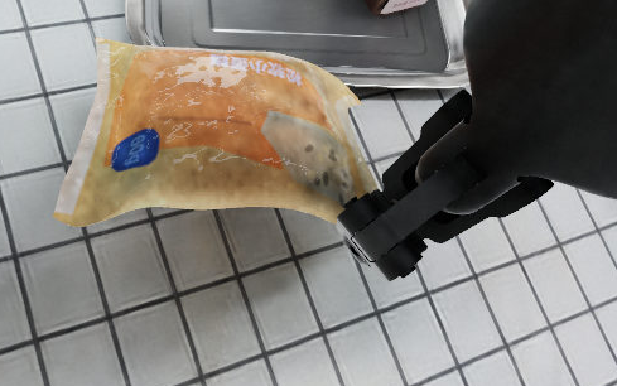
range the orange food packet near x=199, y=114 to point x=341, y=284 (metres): 0.140
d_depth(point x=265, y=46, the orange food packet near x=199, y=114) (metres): 0.118
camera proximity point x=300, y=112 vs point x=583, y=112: point x=583, y=112
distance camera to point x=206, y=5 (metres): 0.323
